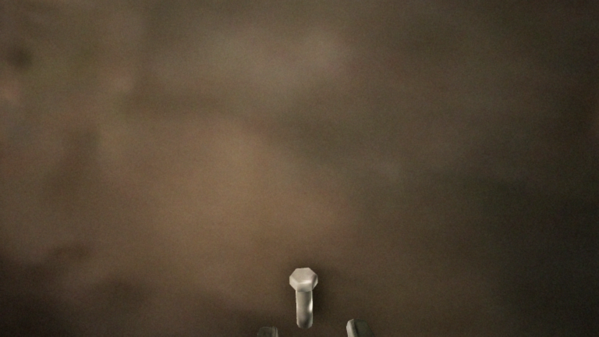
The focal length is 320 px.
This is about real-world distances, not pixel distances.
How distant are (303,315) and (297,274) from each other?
0.014 m

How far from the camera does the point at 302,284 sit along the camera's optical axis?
101 mm

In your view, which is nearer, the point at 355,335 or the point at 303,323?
the point at 355,335

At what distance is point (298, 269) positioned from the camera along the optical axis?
0.351ft

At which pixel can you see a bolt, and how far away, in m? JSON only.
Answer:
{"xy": [301, 279], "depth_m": 0.102}

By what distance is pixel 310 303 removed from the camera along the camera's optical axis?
10.6cm

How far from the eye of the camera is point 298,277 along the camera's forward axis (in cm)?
10.3

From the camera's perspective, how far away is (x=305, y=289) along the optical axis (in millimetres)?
101

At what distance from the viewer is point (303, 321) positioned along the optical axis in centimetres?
10.7

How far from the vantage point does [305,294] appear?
10.4 centimetres

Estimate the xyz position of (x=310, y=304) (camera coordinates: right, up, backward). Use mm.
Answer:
(3, -45, -106)

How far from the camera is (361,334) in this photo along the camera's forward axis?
8.7 centimetres

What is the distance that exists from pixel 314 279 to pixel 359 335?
0.022m

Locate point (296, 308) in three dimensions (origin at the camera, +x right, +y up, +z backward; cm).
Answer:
(-0.1, -4.7, -10.8)

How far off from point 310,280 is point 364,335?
0.023 metres
